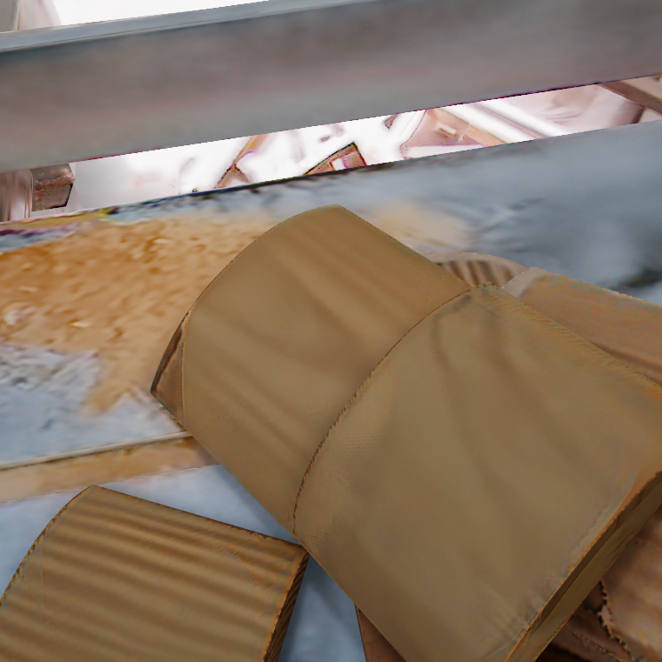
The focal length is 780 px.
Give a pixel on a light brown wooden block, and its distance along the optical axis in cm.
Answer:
(443, 471), 24.9 cm

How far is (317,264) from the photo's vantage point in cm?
34.3

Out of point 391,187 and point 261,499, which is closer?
point 261,499

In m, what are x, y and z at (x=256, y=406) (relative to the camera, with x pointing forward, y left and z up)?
(0.320, 0.031, -0.031)

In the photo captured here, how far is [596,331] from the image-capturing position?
0.283m

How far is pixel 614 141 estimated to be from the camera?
44.2 cm

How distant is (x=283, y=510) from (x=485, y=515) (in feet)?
0.321

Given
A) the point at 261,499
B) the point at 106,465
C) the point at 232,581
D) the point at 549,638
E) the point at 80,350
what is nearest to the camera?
the point at 549,638

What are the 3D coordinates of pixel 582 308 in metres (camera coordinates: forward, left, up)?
(0.295, -0.095, 0.009)

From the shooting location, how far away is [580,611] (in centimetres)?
25.2

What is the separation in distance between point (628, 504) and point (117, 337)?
0.254m

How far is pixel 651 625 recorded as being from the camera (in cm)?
23.7

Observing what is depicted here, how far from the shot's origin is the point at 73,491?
33.9 centimetres

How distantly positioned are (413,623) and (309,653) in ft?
0.220

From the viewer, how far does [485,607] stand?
9.05 inches

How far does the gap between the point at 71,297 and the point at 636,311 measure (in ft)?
0.883

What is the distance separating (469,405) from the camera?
253 mm

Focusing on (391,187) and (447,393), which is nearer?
(447,393)
